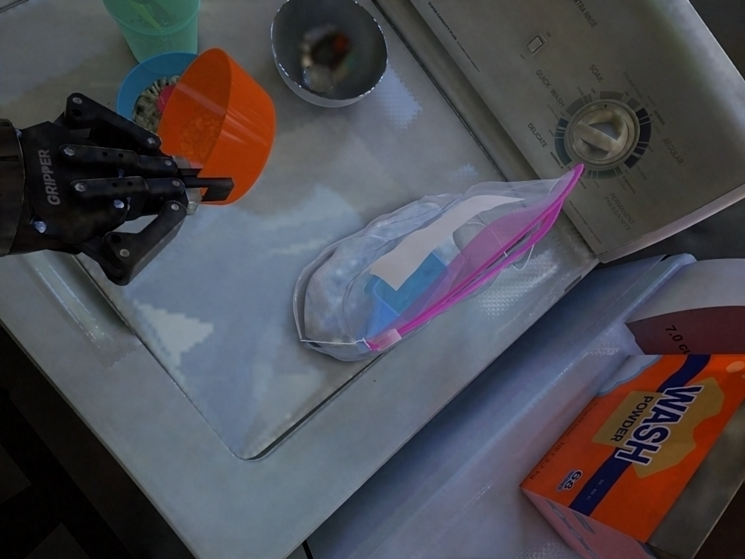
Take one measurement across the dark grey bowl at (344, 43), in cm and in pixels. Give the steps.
Physical size: about 12.0 cm
Edges: (273, 53), (387, 53)
Size in pixels = 387 - 273 = 114 px
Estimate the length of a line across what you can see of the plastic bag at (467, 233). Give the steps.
Physical size: about 30.4 cm
Edges: (298, 333), (583, 166)
Size in pixels = sqrt((583 - 298)^2 + (333 - 166)^2) = 330 px
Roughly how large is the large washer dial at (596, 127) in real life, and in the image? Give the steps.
Physical size: about 6.3 cm
Edges: (581, 113), (623, 154)
Size in pixels = sqrt((623 - 581)^2 + (154 - 113)^2) = 59 px
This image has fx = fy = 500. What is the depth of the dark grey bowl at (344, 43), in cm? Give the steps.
Depth = focal length * physical size / size in pixels = 500 * 12.0 / 114 = 52.6 cm
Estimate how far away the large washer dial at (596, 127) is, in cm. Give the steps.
Depth = focal length * physical size / size in pixels = 500 * 6.3 / 59 = 53.4 cm
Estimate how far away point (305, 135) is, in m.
0.549
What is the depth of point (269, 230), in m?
0.523
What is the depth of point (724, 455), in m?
0.412
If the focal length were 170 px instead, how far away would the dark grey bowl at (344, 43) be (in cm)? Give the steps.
Depth = focal length * physical size / size in pixels = 170 * 12.0 / 114 = 17.9 cm
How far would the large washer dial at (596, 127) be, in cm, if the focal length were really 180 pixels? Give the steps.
Depth = focal length * physical size / size in pixels = 180 * 6.3 / 59 = 19.2 cm
